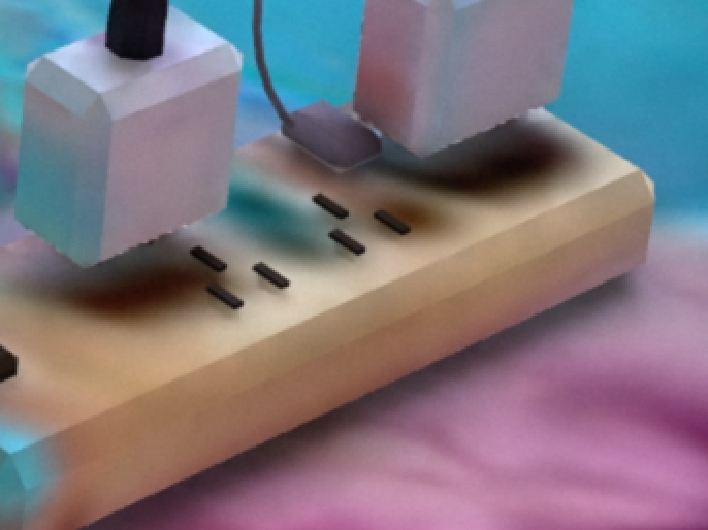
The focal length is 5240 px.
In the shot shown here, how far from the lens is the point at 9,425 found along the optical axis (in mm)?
942

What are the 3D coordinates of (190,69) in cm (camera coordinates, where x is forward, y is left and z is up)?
(96.9, 3.0, 3.6)

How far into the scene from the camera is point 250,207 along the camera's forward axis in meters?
1.011

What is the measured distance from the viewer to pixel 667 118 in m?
1.093

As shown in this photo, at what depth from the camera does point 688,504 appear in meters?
0.984

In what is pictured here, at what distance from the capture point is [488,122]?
40.49 inches

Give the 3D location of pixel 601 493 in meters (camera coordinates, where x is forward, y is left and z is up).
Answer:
(0.989, -0.047, -0.043)

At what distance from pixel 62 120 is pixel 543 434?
4.58 inches

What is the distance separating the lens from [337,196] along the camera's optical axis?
1017 mm

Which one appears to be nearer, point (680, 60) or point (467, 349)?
point (467, 349)

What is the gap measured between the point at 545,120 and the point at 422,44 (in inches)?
1.97

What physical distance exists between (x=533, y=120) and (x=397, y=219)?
0.052 m

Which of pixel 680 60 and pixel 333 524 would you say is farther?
pixel 680 60

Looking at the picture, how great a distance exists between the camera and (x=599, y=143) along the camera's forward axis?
108.8 cm

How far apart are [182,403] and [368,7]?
0.329 feet

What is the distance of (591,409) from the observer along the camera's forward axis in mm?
1009
